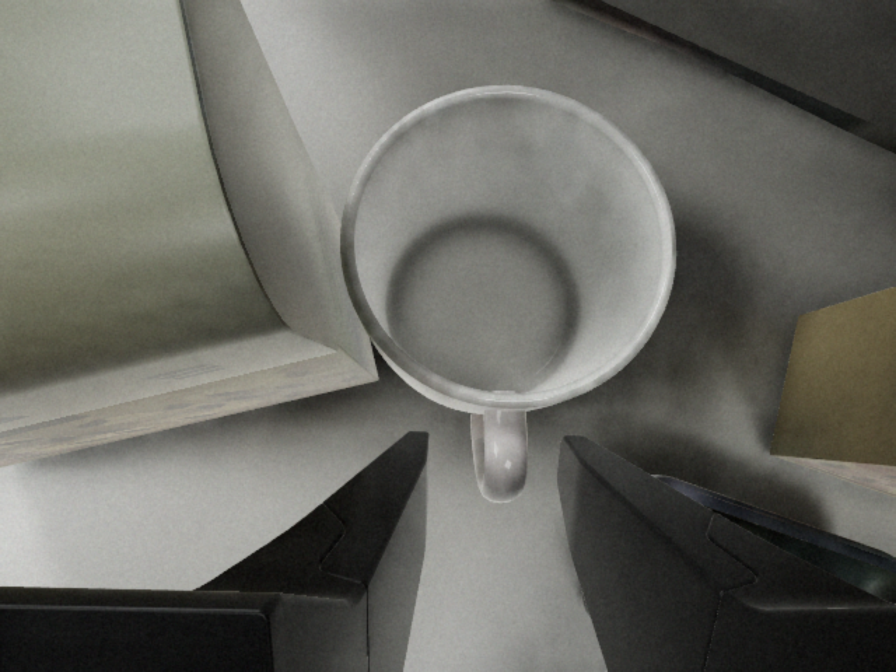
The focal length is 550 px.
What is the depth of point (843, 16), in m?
0.114
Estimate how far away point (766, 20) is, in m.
0.127
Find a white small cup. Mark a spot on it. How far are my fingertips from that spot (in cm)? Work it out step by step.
Where the fingertips would meet: pixel (493, 459), depth: about 10.6 cm
White small cup: pixel (455, 234), depth: about 15.3 cm
Forward = object depth - fingertip depth = 15.3 - 10.6 = 4.7 cm
Right of the fingertips: about -0.7 cm
Down from the fingertips: about -5.2 cm
Distance = sqrt(forward^2 + right^2 + down^2) = sqrt(4.7^2 + (-0.7)^2 + (-5.2)^2) = 7.0 cm
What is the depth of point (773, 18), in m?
0.125
